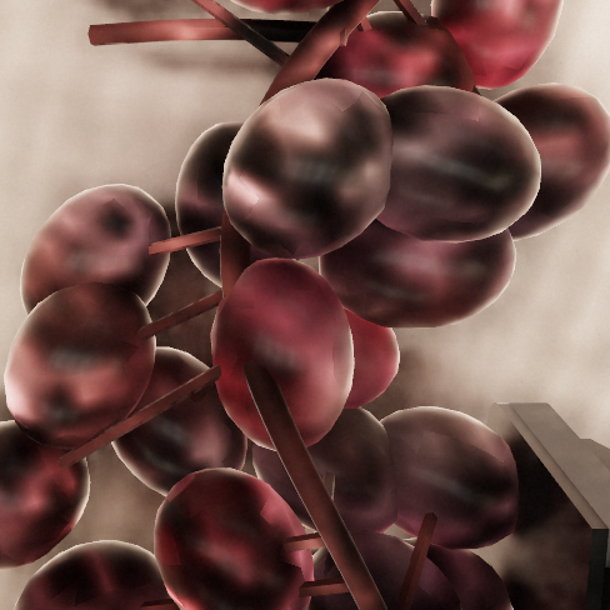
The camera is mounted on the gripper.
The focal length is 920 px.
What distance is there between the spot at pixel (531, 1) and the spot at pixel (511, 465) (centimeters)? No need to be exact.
5
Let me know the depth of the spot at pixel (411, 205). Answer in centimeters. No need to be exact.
9
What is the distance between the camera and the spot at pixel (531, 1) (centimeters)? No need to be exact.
10
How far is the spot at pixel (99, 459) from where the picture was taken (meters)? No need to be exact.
0.14
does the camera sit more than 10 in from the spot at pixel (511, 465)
No.
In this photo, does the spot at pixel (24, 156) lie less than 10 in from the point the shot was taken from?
Yes.
